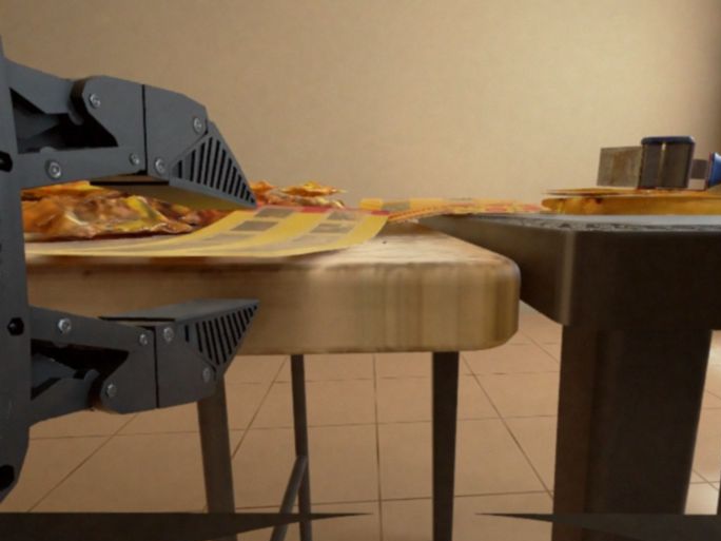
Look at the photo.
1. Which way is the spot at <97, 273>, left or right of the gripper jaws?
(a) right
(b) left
(b)
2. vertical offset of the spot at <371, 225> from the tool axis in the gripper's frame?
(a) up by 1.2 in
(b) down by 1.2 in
(a)
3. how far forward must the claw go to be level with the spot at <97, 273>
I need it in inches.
0.4 in.
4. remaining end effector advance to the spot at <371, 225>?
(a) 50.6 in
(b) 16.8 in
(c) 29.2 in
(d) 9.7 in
(d)
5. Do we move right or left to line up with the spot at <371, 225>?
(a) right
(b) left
(a)
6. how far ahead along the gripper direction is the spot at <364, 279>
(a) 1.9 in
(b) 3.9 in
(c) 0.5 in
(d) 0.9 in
(d)
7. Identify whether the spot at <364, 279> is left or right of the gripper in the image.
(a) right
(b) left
(a)
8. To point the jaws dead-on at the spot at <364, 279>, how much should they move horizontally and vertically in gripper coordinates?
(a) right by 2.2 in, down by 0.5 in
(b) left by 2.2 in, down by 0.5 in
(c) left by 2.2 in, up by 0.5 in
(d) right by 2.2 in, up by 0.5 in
(a)
